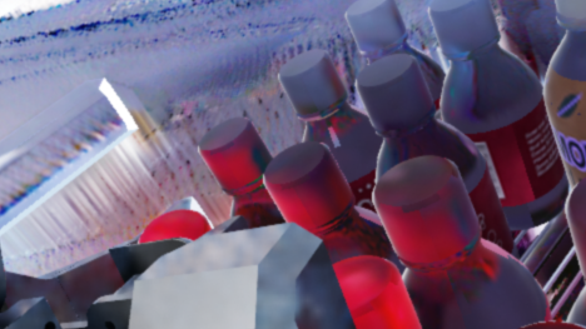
Prompt: What's the length of the vector from the spot at [122, 324] to the spot at [441, 278]? Use cm. Return JSON.
Response: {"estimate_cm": 9.3}

Prompt: Estimate how far from the lens the spot at [415, 200] is. Use cm. Return JSON.
Response: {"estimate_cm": 17.5}

Prompt: Let me know the depth of the spot at [331, 135]. Use cm. Return JSON.
Response: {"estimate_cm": 30.6}

Prompt: Do you think the spot at [122, 324] or the spot at [468, 33] is closer to the camera? Return JSON.
Response: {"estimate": "spot at [122, 324]"}

Prompt: Could you tell me how far apart the spot at [392, 91] and the spot at [468, 33] really are? Use cm. Return JSON.
Response: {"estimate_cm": 5.8}

Prompt: From the camera's point of view, is the spot at [441, 278] or the spot at [392, 91] farther away? Return JSON.
Response: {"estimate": "spot at [392, 91]"}

Prompt: The spot at [478, 9] is how far from the camera? Use cm. Return JSON.
Response: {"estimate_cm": 27.2}

Prompt: Find the real distance, not the image one, between the spot at [478, 9] and the spot at [331, 135]. Use cm. Return JSON.
Response: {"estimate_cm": 8.9}

